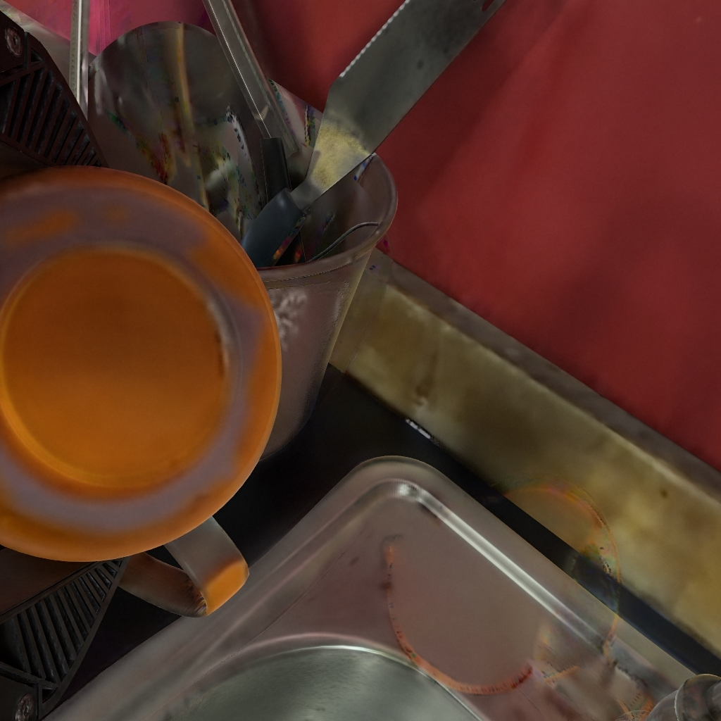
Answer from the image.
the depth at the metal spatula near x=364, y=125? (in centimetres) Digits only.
35.5

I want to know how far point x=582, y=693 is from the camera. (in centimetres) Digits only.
33.2

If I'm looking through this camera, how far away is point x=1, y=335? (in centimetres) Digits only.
13.8

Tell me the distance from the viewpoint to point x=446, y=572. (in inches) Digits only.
14.4

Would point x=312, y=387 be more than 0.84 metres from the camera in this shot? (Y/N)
N

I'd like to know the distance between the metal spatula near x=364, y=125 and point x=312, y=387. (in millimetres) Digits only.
130

